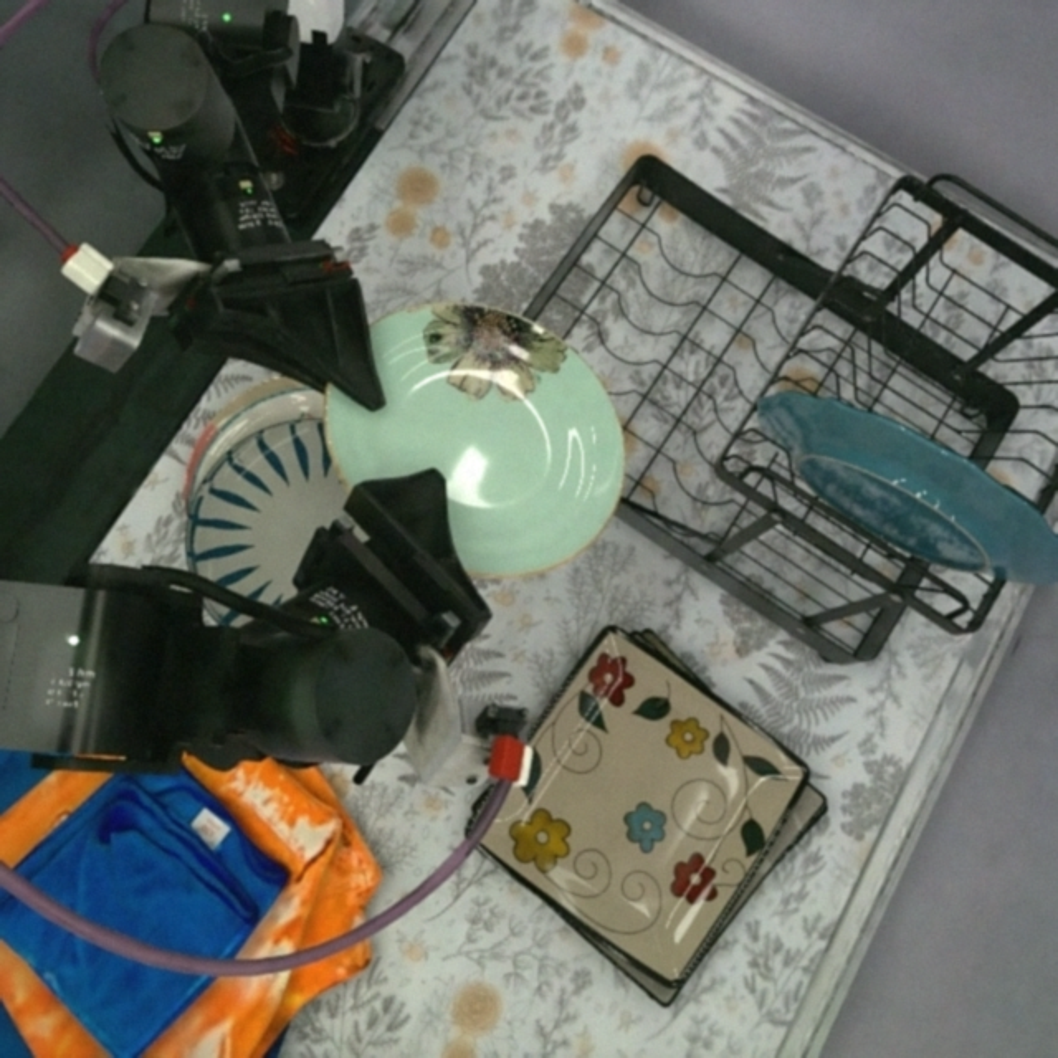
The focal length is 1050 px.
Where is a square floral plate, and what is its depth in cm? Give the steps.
Location: (698, 787)
Opposite edges: (564, 917), (719, 696)
Size in the image = sqrt((719 - 564)**2 + (917 - 696)**2) = 270 px
Real size ~ 21.6 cm
Depth = focal length * real size / size in the image = 1050 * 21.6 / 270 = 84.0 cm
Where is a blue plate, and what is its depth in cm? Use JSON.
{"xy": [830, 440], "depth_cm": 61.8}
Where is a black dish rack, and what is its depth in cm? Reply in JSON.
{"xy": [875, 313], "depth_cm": 92.7}
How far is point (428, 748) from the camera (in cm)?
54.6
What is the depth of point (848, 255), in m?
0.736
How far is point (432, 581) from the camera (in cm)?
54.3
